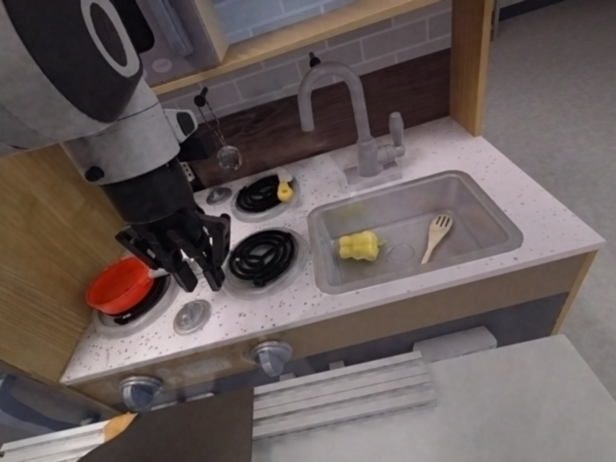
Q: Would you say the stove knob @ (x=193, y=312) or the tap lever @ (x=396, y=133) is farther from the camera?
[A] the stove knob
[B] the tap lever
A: B
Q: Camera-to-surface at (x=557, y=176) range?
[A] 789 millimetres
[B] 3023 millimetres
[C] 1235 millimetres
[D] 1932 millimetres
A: C
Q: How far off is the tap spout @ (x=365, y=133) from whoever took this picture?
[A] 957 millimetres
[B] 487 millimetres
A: B
